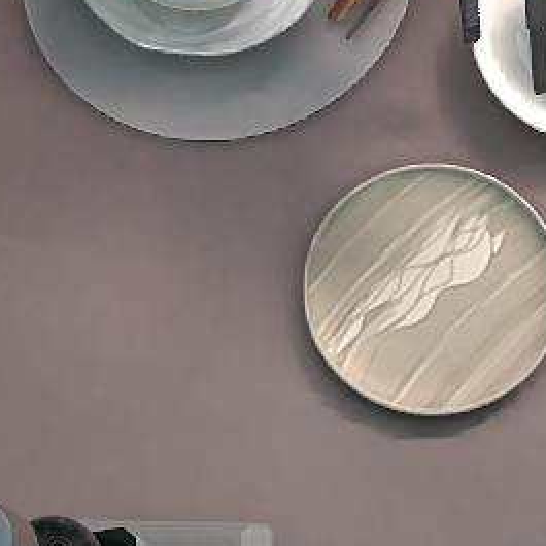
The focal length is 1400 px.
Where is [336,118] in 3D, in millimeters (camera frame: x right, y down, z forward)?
(53, -127, 1148)

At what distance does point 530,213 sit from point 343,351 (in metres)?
0.183

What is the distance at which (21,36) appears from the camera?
1199 millimetres

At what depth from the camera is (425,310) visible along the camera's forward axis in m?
1.086

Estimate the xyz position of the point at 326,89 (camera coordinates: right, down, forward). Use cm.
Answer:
(4.4, -15.1, 115.1)

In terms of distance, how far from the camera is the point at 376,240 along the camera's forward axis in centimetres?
110.6

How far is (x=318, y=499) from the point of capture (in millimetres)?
1061

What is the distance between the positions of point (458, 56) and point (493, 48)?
4.3cm

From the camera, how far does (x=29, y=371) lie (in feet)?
3.656

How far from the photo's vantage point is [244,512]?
106.5cm

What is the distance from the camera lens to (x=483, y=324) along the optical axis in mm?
1078

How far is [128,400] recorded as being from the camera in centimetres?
109.9

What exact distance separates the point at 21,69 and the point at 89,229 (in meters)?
0.158
